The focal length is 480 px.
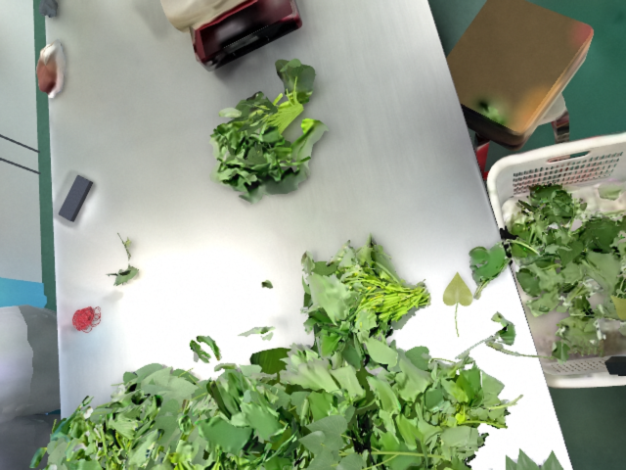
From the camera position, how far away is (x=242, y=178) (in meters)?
1.289

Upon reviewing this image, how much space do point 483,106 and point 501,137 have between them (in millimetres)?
104

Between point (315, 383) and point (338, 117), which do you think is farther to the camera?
point (338, 117)

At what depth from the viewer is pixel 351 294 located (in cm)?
105.4

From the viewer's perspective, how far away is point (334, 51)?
1308 millimetres

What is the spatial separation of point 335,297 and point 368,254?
0.139 metres

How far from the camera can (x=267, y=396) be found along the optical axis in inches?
39.23

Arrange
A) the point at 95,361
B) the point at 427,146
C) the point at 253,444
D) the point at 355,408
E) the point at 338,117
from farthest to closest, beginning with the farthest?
the point at 95,361
the point at 338,117
the point at 427,146
the point at 355,408
the point at 253,444

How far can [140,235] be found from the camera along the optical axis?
1402mm

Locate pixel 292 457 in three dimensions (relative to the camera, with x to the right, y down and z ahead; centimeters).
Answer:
(-3.9, 43.5, 93.9)

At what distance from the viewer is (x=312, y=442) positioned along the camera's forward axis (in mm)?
917

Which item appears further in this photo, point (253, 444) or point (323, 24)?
point (323, 24)

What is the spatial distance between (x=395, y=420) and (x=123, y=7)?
153.9 centimetres

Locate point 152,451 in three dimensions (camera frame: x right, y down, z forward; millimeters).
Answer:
(-356, 480, 1064)

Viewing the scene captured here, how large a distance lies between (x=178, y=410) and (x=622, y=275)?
1266 mm

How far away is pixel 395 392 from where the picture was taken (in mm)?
1011

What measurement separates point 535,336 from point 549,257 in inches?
9.57

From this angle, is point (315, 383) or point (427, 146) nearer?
point (315, 383)

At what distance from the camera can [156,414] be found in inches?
42.62

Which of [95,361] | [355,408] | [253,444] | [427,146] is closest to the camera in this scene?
[253,444]

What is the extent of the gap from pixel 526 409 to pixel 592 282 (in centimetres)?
64.1

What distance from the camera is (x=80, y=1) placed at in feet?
5.575

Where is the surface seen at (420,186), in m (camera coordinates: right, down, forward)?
(0.257, -0.116, 1.151)
